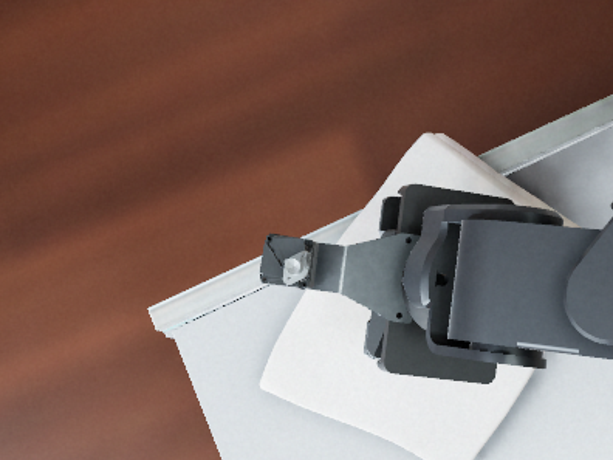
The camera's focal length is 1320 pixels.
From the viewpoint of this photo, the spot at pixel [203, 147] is 1.6 m away.
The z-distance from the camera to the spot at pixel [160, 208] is 1.6 m.
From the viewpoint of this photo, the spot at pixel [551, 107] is 1.6 m away.
